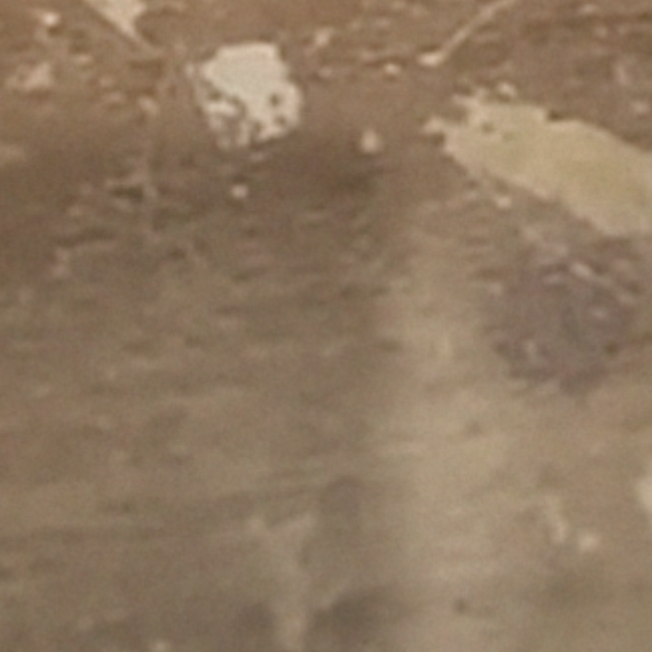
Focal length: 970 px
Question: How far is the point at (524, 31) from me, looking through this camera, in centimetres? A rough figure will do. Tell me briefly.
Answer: 11 centimeters or so.

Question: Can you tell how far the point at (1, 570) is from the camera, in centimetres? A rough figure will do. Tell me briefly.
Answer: I'd say 11 centimeters.

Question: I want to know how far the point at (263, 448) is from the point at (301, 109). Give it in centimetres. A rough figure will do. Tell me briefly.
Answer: roughly 4 centimeters

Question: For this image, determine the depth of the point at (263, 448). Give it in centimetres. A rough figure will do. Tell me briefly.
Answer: Close to 11 centimeters.

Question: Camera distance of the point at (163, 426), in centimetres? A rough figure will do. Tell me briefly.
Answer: Maybe 11 centimeters.

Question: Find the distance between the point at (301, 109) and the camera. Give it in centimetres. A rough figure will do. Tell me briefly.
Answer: About 11 centimeters.

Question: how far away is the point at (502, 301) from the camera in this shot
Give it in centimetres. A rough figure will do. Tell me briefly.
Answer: Roughly 11 centimeters.

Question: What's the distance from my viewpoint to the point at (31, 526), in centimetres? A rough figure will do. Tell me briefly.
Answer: Depth: 11 centimeters.

